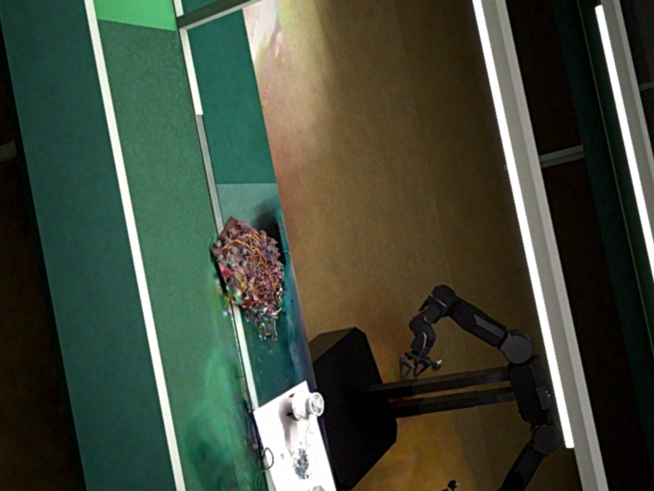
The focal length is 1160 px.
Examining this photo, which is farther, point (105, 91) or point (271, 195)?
point (271, 195)

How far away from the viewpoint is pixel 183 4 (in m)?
4.10

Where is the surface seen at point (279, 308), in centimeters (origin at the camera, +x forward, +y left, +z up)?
(422.1, 17.3, -23.0)

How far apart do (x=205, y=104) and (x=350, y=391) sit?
5.953 feet

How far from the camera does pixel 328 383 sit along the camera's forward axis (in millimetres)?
5254

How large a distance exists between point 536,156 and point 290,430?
176.0 centimetres

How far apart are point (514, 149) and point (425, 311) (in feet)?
6.20

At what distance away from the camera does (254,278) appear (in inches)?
159.71

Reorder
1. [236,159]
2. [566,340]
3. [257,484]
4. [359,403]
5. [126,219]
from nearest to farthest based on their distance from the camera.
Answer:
1. [566,340]
2. [126,219]
3. [257,484]
4. [236,159]
5. [359,403]

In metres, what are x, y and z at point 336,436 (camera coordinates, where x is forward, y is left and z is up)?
(5.227, -0.045, -0.860)

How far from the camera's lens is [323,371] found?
17.202 feet

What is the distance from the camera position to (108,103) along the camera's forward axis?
12.051 feet

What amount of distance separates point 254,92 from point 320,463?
1.40 m

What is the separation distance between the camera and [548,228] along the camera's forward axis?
2.70 m

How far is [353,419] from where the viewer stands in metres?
5.36

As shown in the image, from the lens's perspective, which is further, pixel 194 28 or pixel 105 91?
pixel 194 28

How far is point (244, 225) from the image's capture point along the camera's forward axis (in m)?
4.07
